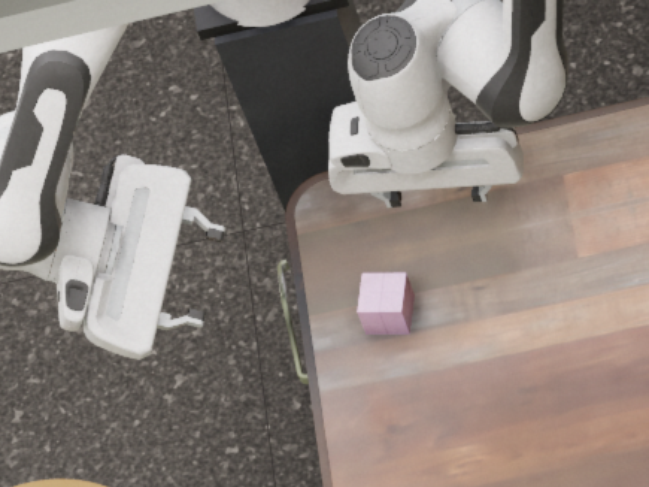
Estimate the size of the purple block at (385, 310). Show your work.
True size ≈ 6.7 cm
Endpoints: (385, 273), (385, 334)
Apparent size = 334 - 273 = 61 px
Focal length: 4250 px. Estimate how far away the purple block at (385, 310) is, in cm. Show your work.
Distance from the camera = focal length × true size / apparent size = 4250 × 6.7 / 61 = 466.8 cm
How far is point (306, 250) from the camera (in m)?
4.731
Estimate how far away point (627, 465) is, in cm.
449.5
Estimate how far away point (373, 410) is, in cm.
460.8
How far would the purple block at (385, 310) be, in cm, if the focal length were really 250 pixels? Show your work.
Distance from the camera = focal length × true size / apparent size = 250 × 6.7 / 61 = 27.5 cm
